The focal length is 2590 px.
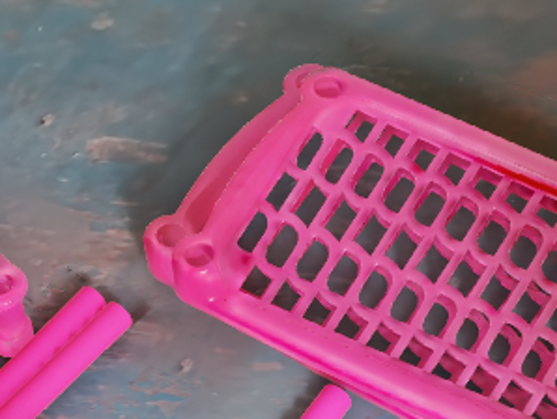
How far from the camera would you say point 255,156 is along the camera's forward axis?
2145 millimetres

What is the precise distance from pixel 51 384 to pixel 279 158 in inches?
10.57

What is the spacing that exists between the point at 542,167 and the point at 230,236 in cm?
26.3

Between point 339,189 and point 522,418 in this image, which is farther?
point 339,189

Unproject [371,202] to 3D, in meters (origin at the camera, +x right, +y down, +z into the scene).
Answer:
(0.076, -0.005, 2.126)

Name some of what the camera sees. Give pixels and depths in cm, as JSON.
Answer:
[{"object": "pink tube leg", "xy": [316, 414], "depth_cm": 204.1}, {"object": "pink grid shelf", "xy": [206, 262], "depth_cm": 211.3}]

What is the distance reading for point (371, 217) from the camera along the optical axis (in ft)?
7.128

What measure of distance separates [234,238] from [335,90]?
172 mm

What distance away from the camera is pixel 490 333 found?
80.51 inches

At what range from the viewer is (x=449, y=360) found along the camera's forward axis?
2.082 meters

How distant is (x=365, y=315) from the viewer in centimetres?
207.0

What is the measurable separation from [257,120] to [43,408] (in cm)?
32.2

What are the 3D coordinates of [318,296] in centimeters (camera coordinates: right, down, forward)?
(3.3, 7.2, 213.5)

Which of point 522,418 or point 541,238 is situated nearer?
point 522,418

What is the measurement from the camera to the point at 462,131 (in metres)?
2.153

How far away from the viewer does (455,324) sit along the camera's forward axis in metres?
2.054

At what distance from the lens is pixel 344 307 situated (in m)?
2.077
